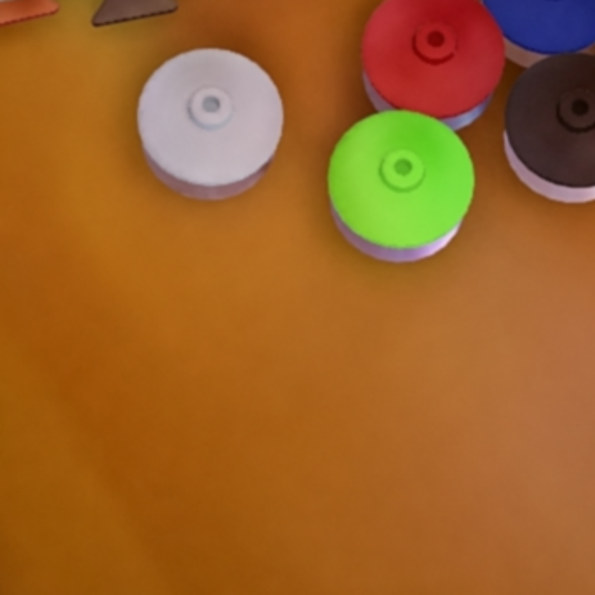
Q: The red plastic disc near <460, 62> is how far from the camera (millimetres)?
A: 686 mm
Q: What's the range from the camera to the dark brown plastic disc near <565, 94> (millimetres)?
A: 682 mm
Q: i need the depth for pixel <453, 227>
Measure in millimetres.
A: 678 mm
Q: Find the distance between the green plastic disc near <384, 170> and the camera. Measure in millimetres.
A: 676 mm
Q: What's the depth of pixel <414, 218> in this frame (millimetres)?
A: 676 mm
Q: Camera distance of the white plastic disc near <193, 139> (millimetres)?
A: 679 mm
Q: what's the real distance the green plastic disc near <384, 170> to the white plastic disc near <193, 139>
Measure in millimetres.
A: 33 mm
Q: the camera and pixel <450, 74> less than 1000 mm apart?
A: Yes
